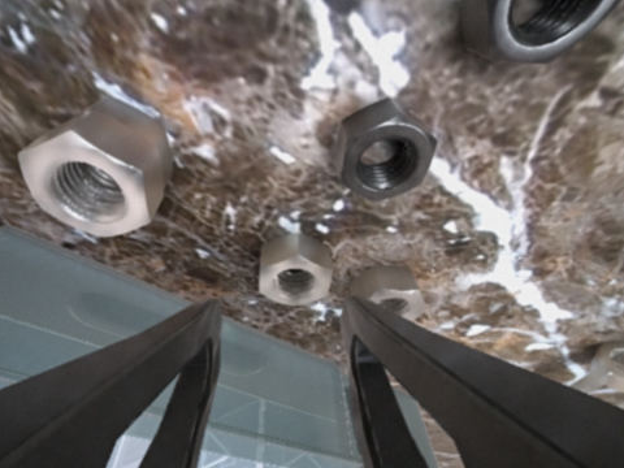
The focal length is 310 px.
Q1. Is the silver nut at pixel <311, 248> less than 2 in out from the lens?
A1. nope

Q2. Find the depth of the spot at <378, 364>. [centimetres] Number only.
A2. 8.5

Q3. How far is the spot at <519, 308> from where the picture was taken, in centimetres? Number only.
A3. 14.2

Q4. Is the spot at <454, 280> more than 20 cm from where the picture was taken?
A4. nope

